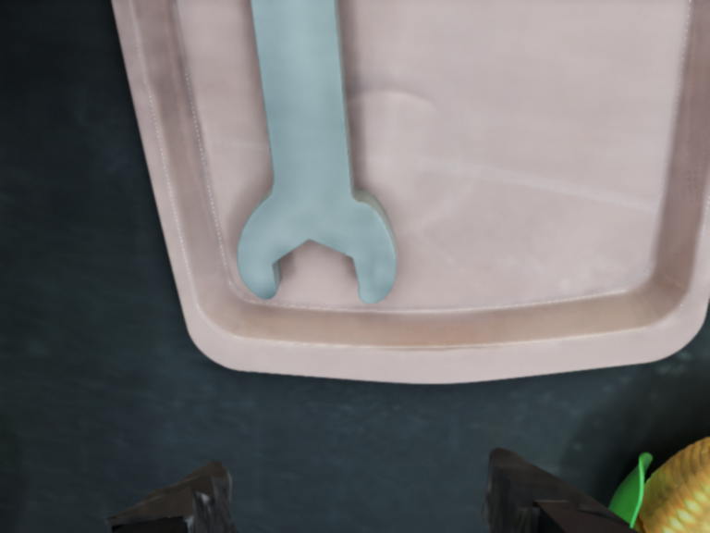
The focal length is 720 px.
Could you tell me how far apart the spot at x=551, y=299 and the grey wrench @ x=312, y=78 really are? Give it in inches. Format: JSON -> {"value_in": 3.7}
Is the spot at x=130, y=327 further back in the scene than the grey wrench @ x=312, y=78? Format: JSON -> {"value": true}
How far off is the spot at x=130, y=327 from the spot at x=529, y=288? Give it in inches. Format: JSON -> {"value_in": 4.9}
The spot at x=420, y=154 is how far from the camera? Give it in inches. Format: JSON -> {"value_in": 7.7}
How far is the spot at x=214, y=349 from me, looking through this camera? Give it in inches. Format: JSON -> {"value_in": 8.5}
Estimate the real-world distance between the spot at x=214, y=349 and the spot at x=420, y=154. Give it in inches. Format: JSON -> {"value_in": 3.3}
